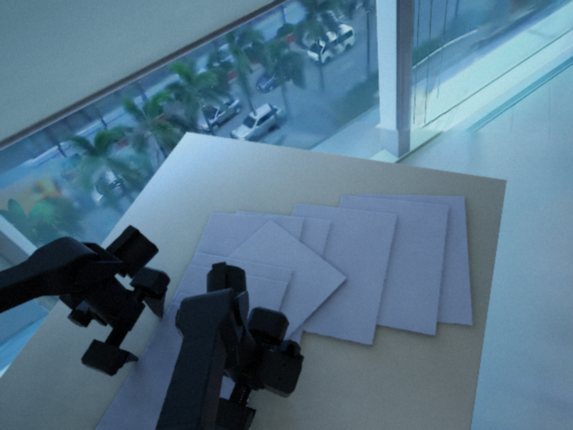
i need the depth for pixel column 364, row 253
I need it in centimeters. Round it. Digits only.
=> 83
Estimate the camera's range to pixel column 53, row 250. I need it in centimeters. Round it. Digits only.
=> 59
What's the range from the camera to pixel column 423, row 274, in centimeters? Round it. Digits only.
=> 78
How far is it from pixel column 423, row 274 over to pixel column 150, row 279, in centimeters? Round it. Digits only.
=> 48
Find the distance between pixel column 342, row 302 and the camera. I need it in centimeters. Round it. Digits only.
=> 77
